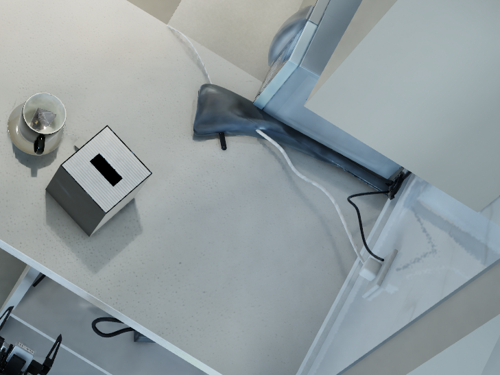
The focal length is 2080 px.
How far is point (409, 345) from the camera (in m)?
3.385
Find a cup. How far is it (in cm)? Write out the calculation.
Position in the image: (34, 103)
Endpoints: (25, 139), (57, 97)
Apparent size = √((57 − 25)² + (139 − 97)²) = 53 px
Physical size ≈ 10.8 cm
Distance = focal length × physical size ÷ apparent size = 2080 × 10.8 ÷ 53 = 423.8 cm
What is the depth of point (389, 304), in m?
3.741
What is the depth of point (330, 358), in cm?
398.5
